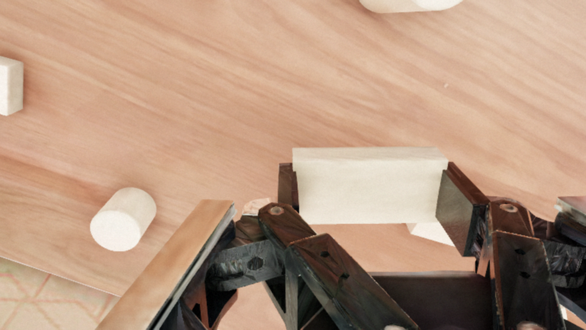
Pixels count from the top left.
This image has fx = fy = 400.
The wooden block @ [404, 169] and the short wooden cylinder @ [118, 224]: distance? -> That's roughly 16.7 centimetres.
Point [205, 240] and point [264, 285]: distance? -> That's roughly 3.5 centimetres.
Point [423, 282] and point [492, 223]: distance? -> That's roughly 3.3 centimetres.
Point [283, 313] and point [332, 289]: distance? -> That's roughly 3.6 centimetres.
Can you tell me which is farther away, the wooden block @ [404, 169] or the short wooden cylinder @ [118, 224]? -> The short wooden cylinder is deeper.
